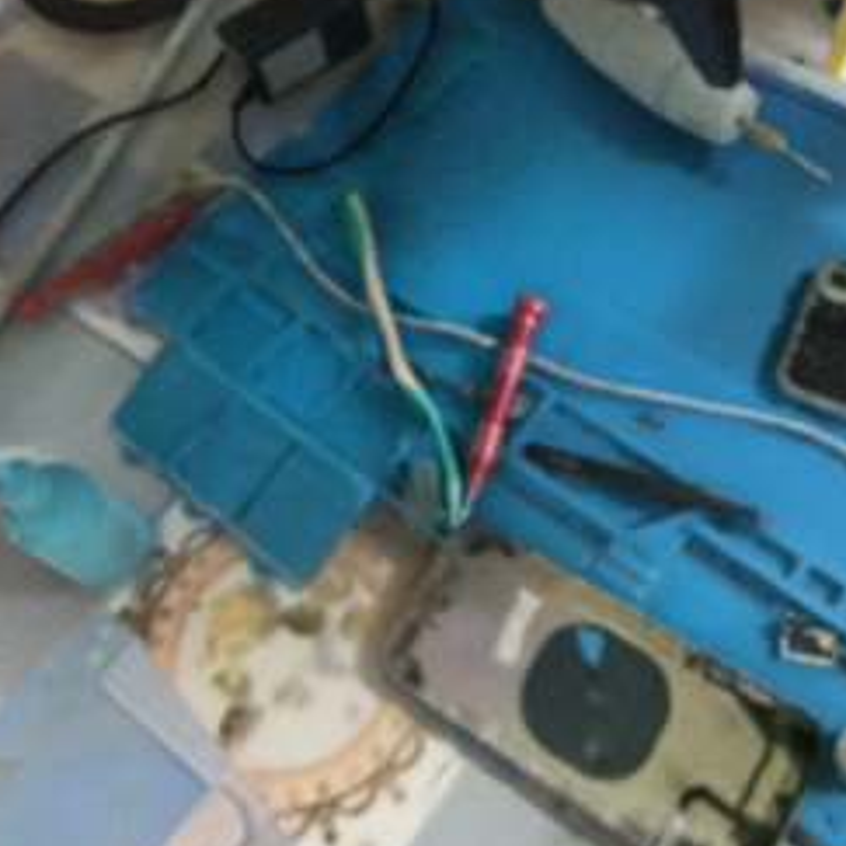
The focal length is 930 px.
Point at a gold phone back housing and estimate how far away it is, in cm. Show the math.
Pixel: (729, 792)
Edges: (411, 595), (789, 822)
Span in the image = √((789 - 411)² + (822 - 595)²) = 441 px
True span ≈ 15.3 cm
Distance = focal length × true span / span in the image = 930 × 15.3 / 441 = 32.3 cm
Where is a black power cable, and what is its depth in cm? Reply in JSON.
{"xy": [245, 99], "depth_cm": 47.8}
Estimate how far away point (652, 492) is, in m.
0.369
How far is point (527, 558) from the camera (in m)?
0.358
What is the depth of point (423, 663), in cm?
35.2
